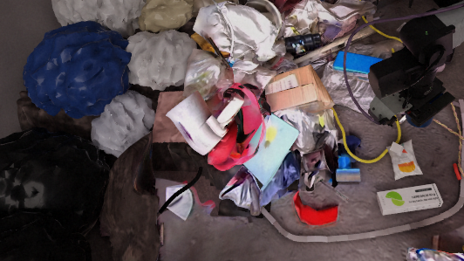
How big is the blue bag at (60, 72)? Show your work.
Actual size ~ 29.9 cm
Opposite edges: (22, 78), (128, 62)
Size in pixels = sqrt((128 - 22)**2 + (78 - 62)**2) = 107 px
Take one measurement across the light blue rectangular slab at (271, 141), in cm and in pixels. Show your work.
Actual size ~ 16.1 cm
Opposite edges: (251, 172), (285, 121)
Size in pixels = sqrt((285 - 251)**2 + (172 - 121)**2) = 61 px
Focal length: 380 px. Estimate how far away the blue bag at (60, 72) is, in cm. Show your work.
Depth = focal length * actual size / size in pixels = 380 * 29.9 / 107 = 106.2 cm
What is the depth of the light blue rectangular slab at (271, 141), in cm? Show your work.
Depth = focal length * actual size / size in pixels = 380 * 16.1 / 61 = 100.3 cm
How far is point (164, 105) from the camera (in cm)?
111.4
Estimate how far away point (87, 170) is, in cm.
100.5
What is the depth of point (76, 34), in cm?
109.0
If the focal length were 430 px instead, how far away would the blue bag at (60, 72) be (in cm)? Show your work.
Depth = focal length * actual size / size in pixels = 430 * 29.9 / 107 = 120.2 cm
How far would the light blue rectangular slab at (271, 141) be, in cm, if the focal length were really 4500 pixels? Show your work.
Depth = focal length * actual size / size in pixels = 4500 * 16.1 / 61 = 1187.7 cm
